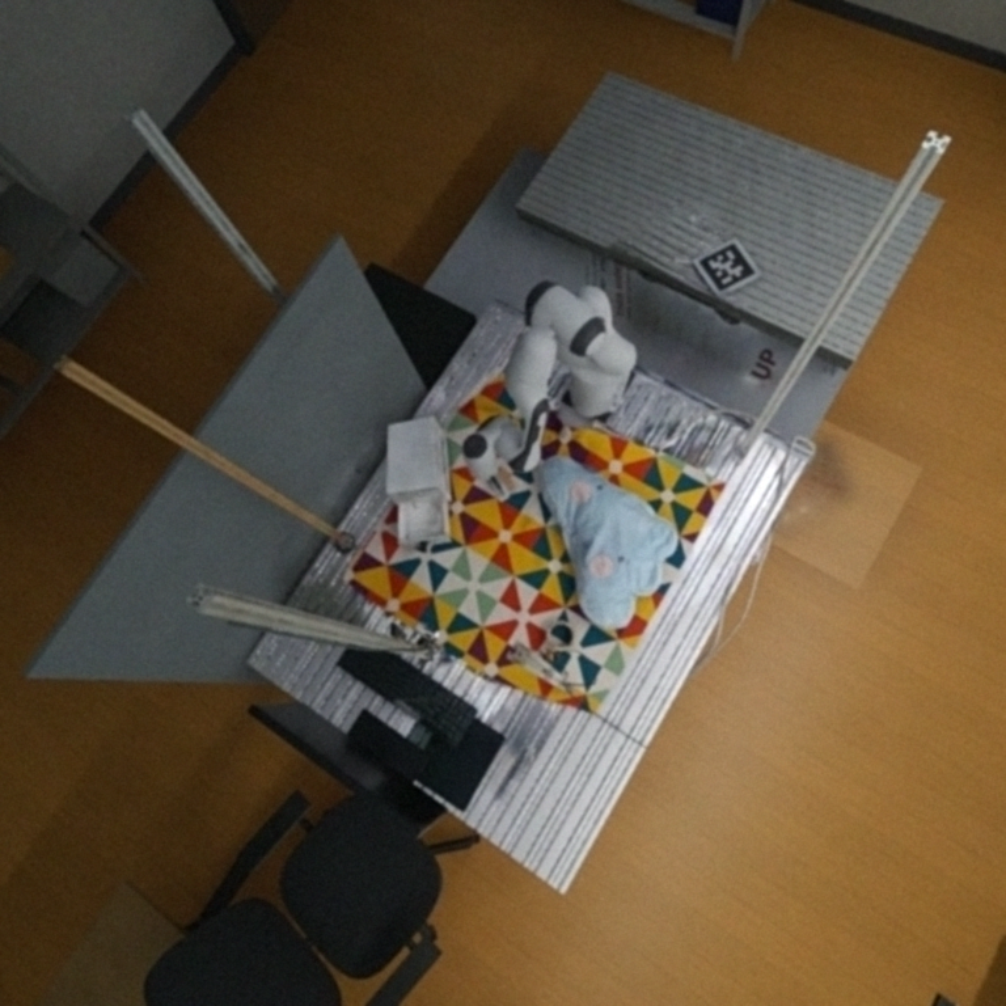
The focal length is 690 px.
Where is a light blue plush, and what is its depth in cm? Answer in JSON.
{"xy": [621, 527], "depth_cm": 208.0}
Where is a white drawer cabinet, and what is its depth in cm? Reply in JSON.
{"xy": [405, 469], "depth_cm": 214.2}
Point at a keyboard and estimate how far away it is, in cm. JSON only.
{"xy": [447, 721], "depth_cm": 210.0}
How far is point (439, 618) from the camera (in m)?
2.203
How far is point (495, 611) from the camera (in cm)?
218.7
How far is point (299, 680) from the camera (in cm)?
221.0
